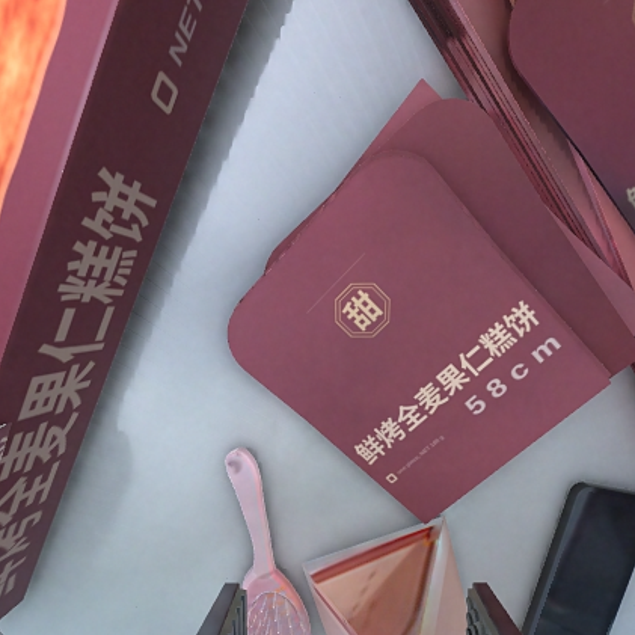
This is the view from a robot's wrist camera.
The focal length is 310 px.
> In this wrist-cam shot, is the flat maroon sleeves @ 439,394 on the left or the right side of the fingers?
right
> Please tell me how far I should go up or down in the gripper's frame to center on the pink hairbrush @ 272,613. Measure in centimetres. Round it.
down 10
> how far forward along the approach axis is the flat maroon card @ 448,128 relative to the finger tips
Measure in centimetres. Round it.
6
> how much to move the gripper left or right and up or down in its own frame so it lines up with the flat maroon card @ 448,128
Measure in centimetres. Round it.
right 5, then up 20
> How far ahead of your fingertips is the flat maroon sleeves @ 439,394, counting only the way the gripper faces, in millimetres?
89
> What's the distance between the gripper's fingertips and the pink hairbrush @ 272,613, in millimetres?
151
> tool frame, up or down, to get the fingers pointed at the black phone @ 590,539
down
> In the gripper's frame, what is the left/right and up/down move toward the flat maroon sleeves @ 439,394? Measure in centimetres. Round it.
right 6, then up 5
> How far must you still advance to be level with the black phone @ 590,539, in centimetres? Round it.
13
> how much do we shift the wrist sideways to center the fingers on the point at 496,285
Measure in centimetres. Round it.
right 9
